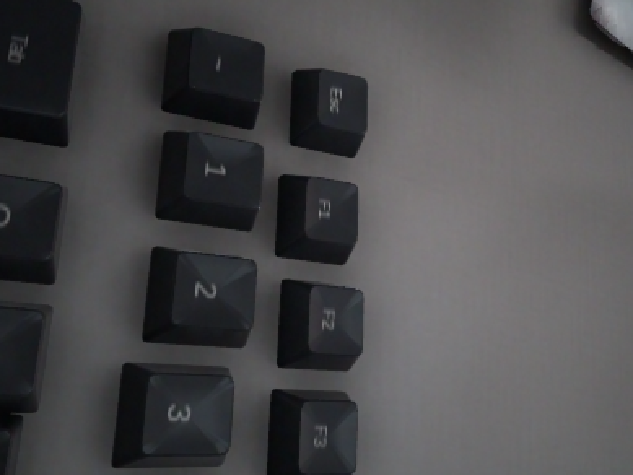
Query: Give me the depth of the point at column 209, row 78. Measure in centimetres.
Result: 12.6
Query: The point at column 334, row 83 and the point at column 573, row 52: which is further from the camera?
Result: point at column 573, row 52
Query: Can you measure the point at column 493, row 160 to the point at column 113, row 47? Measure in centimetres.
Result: 8.6
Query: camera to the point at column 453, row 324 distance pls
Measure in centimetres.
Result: 14.3
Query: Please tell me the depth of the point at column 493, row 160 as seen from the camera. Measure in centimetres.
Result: 15.8
